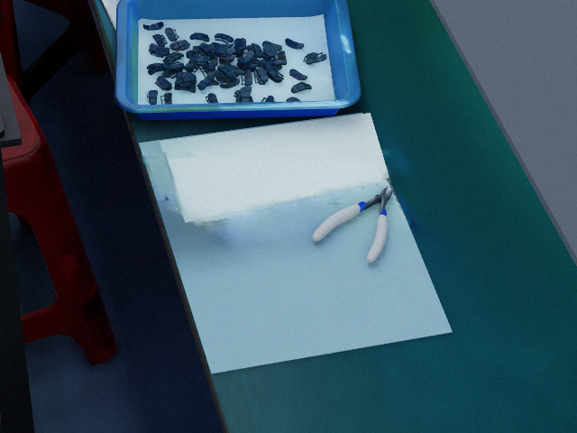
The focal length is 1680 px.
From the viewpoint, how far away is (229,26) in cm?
240.2

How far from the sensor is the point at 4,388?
2.67 meters

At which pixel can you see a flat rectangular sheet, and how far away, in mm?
(269, 288), 2041 mm

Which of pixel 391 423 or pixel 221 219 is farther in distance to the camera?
pixel 221 219

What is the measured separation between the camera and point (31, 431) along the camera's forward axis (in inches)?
108.58

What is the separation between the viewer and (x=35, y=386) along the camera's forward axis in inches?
112.55

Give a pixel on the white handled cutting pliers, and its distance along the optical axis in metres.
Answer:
(354,209), 2.125 metres

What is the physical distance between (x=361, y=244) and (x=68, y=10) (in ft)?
4.60

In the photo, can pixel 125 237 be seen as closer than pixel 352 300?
No

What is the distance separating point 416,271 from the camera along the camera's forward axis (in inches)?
81.39

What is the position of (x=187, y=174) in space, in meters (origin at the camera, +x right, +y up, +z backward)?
(-0.131, 0.055, -2.182)

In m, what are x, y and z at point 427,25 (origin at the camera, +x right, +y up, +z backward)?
(0.202, 0.276, -2.431)

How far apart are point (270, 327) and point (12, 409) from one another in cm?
85.1

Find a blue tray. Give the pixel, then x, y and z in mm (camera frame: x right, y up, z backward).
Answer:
(336, 15), at (68, 284, -2376)

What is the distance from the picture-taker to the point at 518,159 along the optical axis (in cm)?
74.4

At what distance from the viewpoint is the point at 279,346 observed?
1972 millimetres

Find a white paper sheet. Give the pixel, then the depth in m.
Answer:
[308,158], 2.211 m

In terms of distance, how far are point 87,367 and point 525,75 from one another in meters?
2.18

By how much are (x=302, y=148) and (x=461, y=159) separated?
211 mm

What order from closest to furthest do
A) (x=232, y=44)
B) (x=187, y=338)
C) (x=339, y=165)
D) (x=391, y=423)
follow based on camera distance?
(x=391, y=423) → (x=339, y=165) → (x=232, y=44) → (x=187, y=338)

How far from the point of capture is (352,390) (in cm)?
193.0
